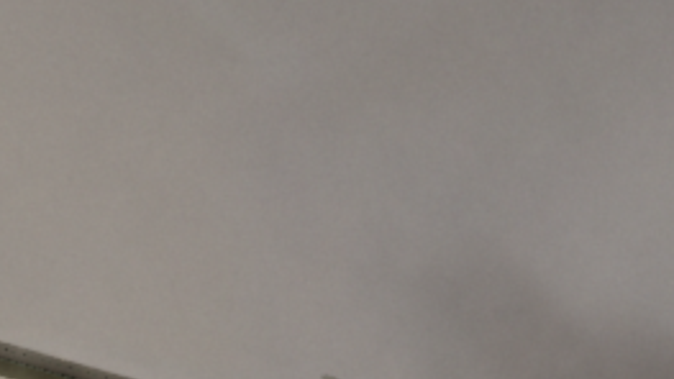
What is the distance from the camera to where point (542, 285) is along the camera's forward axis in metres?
0.341

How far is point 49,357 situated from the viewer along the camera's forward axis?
0.341 meters

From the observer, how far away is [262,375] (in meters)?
0.338

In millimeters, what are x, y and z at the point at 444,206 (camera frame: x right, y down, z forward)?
(32, 5, 333)

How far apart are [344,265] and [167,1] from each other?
94 millimetres

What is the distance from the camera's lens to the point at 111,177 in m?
0.322

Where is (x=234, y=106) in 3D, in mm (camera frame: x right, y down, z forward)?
(-30, -24, 321)

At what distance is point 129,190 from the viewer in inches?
12.71

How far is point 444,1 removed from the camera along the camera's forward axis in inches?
12.68

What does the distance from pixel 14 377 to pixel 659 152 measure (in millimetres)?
207

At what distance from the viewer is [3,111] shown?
12.39 inches

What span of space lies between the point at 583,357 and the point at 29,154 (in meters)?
0.180

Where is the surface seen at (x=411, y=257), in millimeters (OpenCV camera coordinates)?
(22, 21, 335)

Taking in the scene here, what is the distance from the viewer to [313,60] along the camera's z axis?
32.1 centimetres

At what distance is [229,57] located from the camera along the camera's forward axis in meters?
0.319
